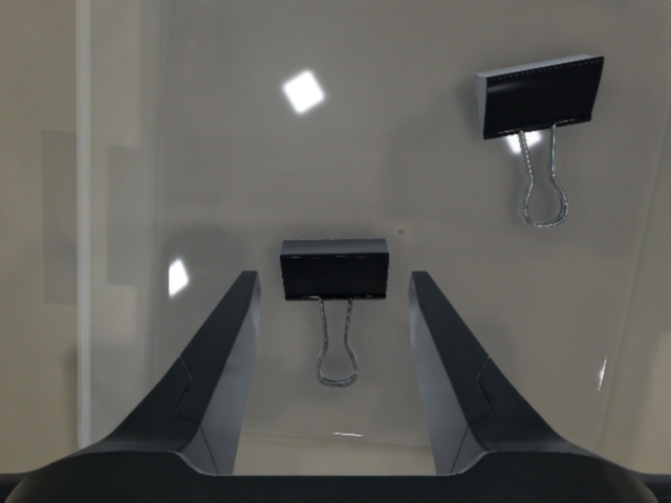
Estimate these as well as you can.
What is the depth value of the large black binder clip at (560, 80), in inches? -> 5.7 in.
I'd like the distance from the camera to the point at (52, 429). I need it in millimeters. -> 182 mm.
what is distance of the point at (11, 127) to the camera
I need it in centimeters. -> 16.2 cm.
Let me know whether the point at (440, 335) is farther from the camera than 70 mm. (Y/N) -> Y.
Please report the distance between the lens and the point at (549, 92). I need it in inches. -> 5.8 in.
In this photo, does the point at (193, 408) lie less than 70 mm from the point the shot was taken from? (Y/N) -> N.
